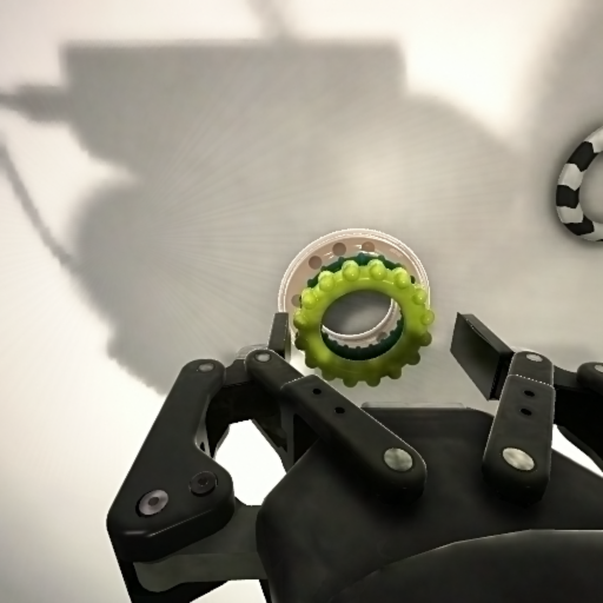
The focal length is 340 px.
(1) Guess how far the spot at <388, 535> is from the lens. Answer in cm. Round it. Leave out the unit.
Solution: 6
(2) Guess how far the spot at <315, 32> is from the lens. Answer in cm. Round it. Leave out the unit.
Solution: 15
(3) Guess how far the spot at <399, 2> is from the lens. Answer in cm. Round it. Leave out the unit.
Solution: 15
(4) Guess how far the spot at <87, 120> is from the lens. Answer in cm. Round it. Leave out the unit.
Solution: 16
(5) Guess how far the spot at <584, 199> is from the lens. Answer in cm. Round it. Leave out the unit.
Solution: 18
